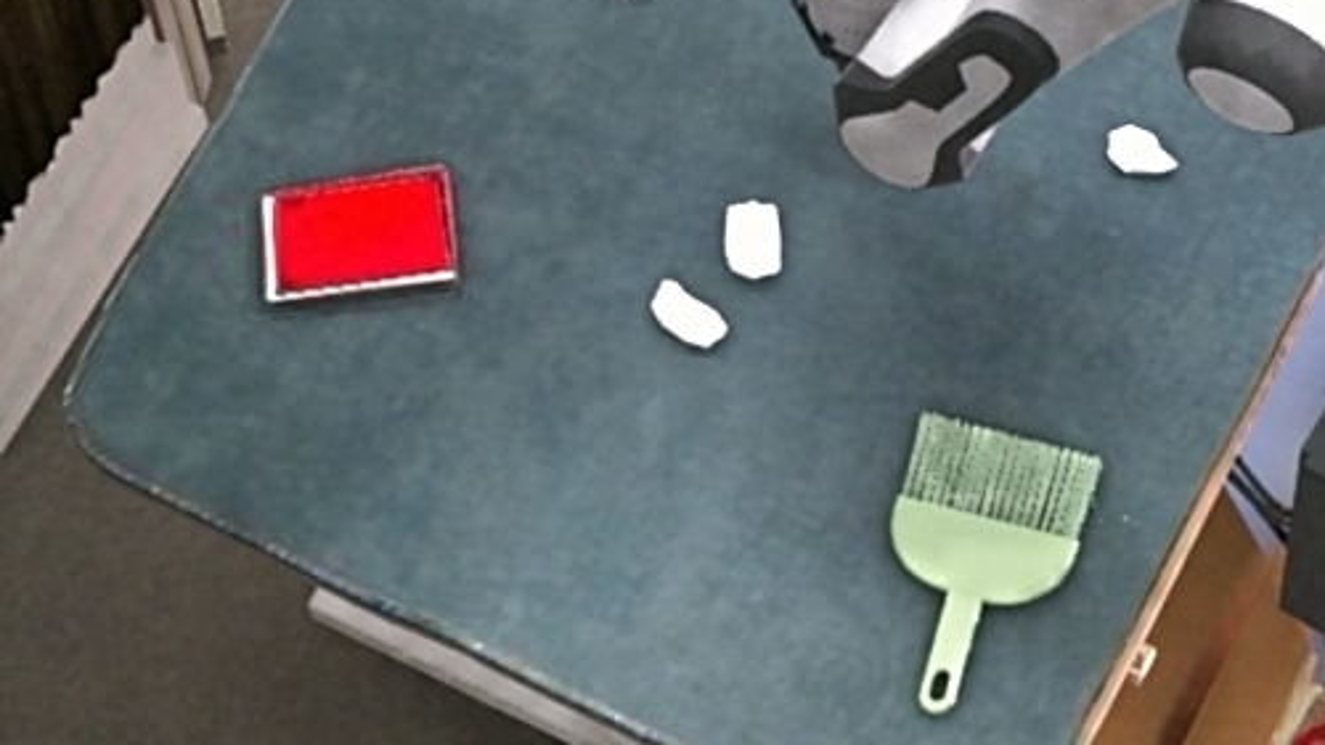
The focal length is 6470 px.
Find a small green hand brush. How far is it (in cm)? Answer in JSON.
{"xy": [1042, 558], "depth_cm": 424.1}
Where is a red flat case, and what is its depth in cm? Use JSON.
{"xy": [356, 221], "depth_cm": 435.1}
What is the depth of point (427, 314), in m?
4.336
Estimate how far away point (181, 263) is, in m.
4.354
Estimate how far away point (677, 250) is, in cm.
435.2
